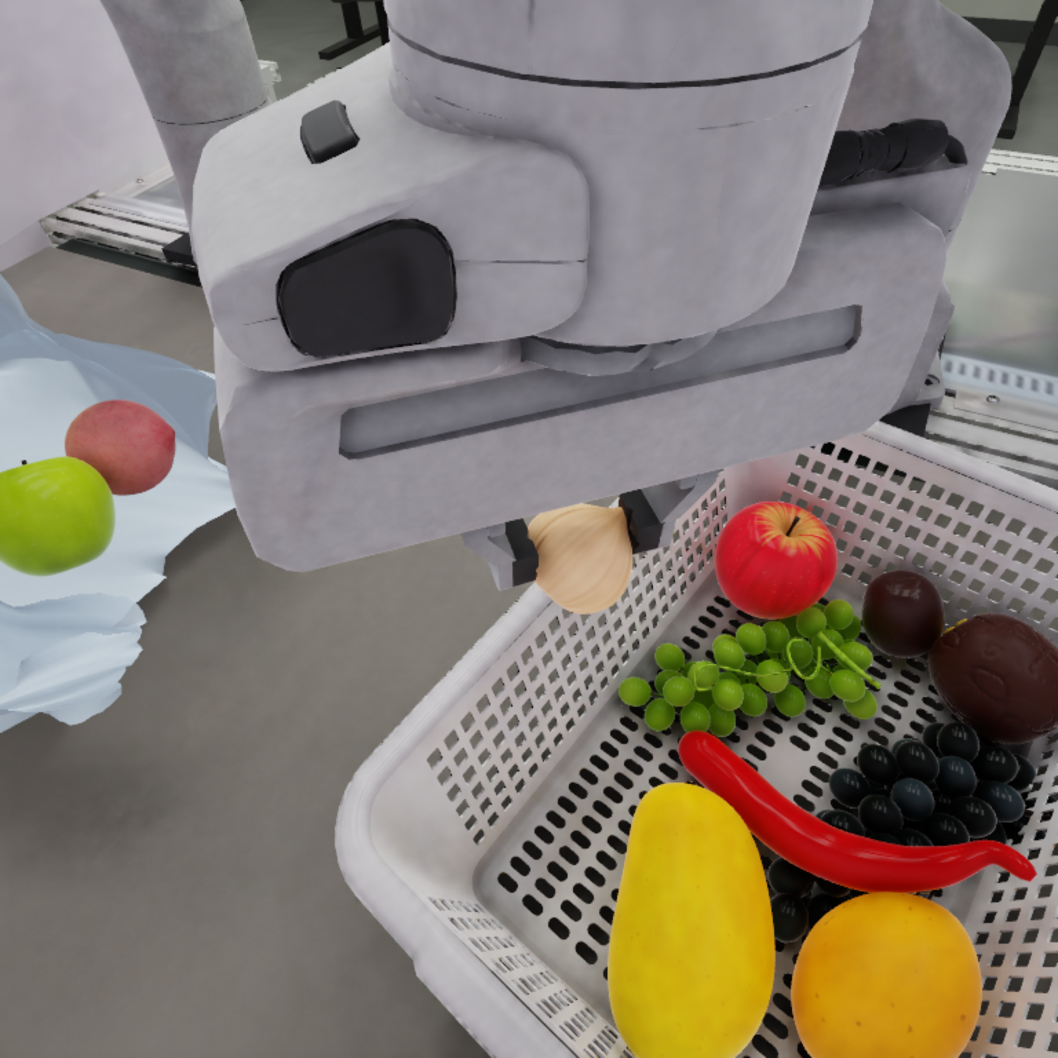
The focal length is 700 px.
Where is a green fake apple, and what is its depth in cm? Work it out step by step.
Pixel: (54, 510)
Opposite edges: (57, 457), (57, 572)
Apparent size = 572 - 457 = 115 px
True size ≈ 7.5 cm
Distance from the camera = focal length × true size / apparent size = 700 × 7.5 / 115 = 45.7 cm
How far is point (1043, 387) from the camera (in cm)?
57.3
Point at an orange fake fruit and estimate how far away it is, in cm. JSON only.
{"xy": [915, 966], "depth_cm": 25.8}
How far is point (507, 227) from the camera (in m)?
0.119
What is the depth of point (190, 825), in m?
0.374
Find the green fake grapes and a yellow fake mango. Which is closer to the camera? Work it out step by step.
Green fake grapes: pixel (832, 638), depth ≈ 39.1 cm
Yellow fake mango: pixel (701, 863), depth ≈ 29.3 cm
Compare the depths: 29.3 < 39.1
Answer: yellow fake mango
